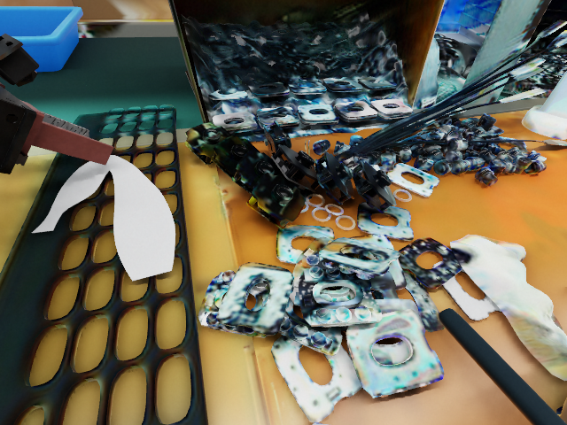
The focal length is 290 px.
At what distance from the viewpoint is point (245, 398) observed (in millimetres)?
166

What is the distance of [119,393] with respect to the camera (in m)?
0.16

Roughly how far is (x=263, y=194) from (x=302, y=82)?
0.25 metres

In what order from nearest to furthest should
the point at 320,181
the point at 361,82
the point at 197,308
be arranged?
the point at 197,308
the point at 320,181
the point at 361,82

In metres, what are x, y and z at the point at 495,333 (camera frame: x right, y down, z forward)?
(0.148, 0.085, 0.204)

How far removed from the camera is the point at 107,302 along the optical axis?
202 millimetres

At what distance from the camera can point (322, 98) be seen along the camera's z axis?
41.7 cm

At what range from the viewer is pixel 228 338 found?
0.19m

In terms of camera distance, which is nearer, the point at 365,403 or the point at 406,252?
the point at 365,403

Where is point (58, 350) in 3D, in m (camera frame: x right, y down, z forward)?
(-0.137, 0.084, 0.178)

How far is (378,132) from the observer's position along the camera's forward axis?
1.171 feet

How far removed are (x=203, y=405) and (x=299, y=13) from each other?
53.1 cm

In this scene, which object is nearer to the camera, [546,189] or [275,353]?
[275,353]

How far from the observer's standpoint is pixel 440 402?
0.17 m

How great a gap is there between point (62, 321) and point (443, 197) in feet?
1.12

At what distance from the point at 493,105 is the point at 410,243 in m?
0.38

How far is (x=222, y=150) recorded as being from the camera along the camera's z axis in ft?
0.97
